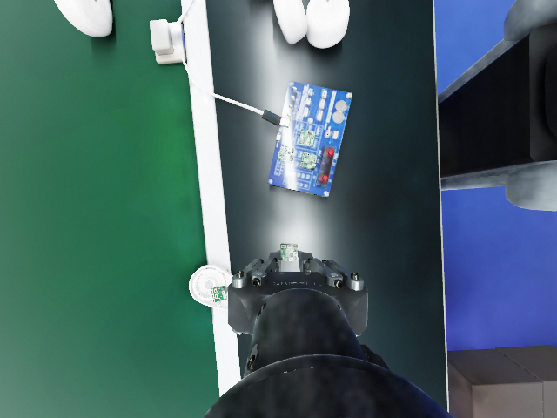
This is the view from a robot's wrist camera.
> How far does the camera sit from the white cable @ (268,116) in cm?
25.9 centimeters
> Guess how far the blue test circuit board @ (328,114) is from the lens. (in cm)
26.5 centimeters
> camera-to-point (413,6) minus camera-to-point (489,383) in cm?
-58.9 centimeters
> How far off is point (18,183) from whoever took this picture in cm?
30.3 centimeters
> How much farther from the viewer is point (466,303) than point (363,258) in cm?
74.6 centimeters
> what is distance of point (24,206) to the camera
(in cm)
30.4 centimeters
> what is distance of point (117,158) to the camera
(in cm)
29.6 centimeters
